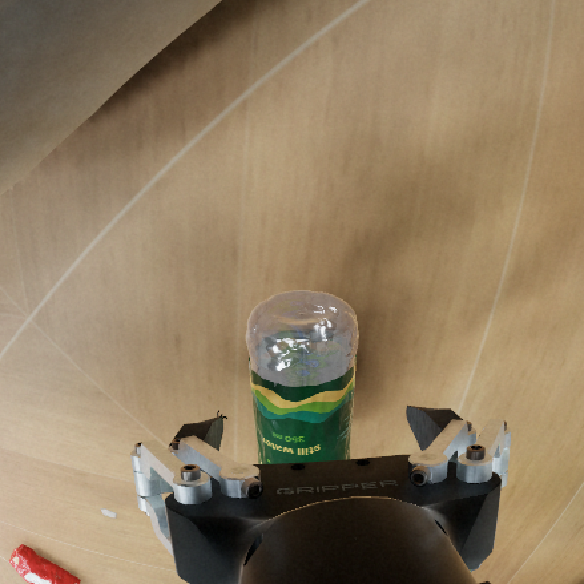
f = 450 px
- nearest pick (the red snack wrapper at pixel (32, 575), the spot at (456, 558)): spot at (456, 558)
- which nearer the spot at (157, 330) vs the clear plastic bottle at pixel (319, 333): clear plastic bottle at pixel (319, 333)
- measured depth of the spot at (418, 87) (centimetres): 19.2
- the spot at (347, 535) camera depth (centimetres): 7.1
